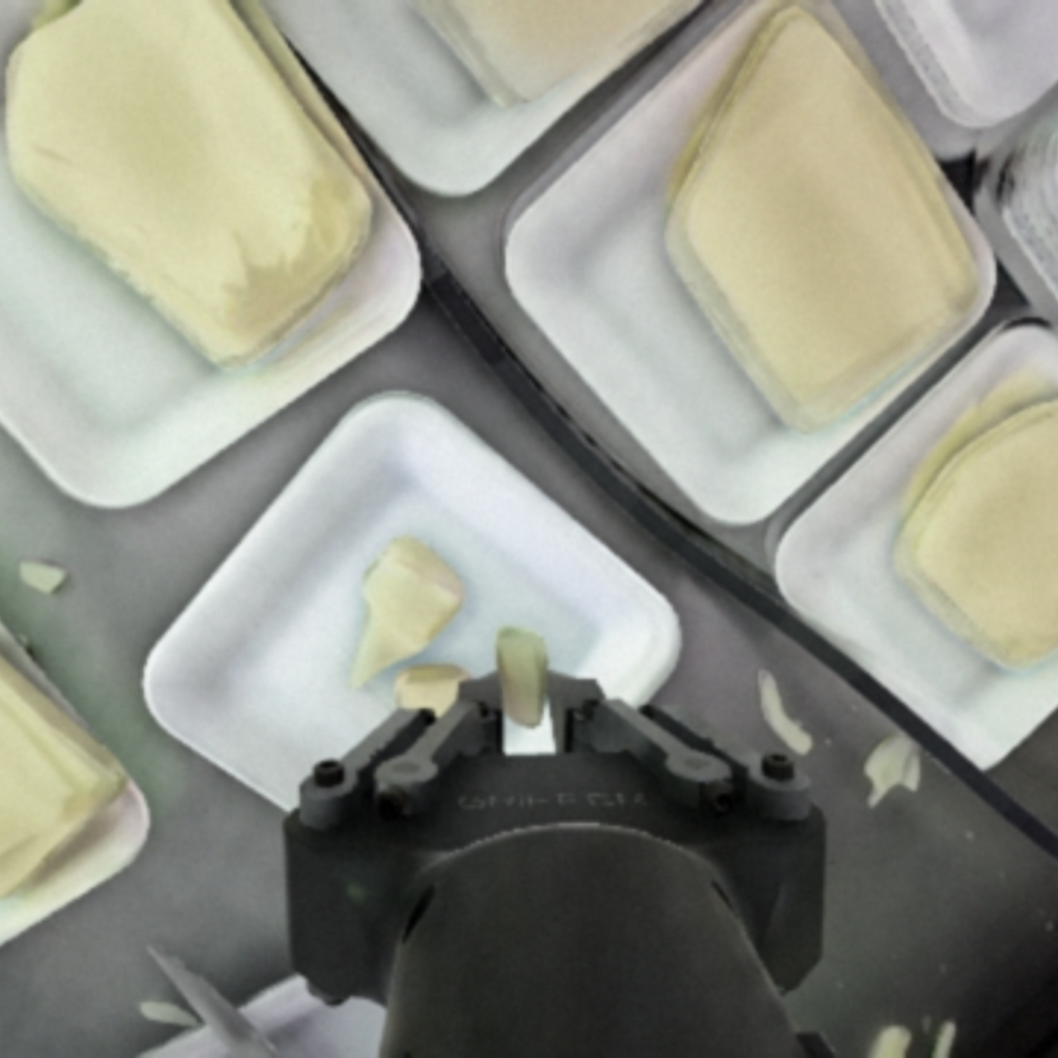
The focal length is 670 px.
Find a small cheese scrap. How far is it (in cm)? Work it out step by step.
Position in the image: (530, 665)
Endpoints: (521, 626), (521, 725)
Size in pixels = 725 - 626 = 99 px
Actual size ≈ 3.5 cm
Depth = focal length * actual size / size in pixels = 670 * 3.5 / 99 = 23.7 cm
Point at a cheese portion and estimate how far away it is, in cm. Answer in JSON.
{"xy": [16, 783], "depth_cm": 22.7}
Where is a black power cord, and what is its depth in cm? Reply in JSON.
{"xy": [553, 421], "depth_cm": 24.5}
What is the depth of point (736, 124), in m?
0.22
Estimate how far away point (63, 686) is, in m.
0.25
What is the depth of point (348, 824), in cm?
11.2
